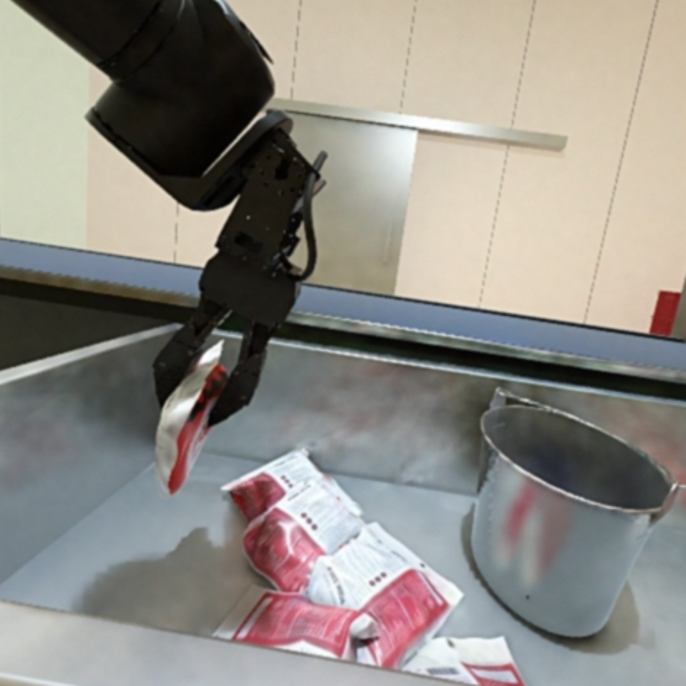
[request] Can you see whether the packet located at (180,438) or the spot at pixel (41,470) is farther from the camera?
A. the spot at pixel (41,470) B. the packet located at (180,438)
[reply] A.
[request] How far does the metal bucket located at (563,531) lie from the point of view of this shot?
A. 28.8 inches B. 14.1 inches
[reply] B.
[request] Depth reading at the spot at pixel (518,559)?
A. 7.9 inches B. 16.1 inches
[reply] B.
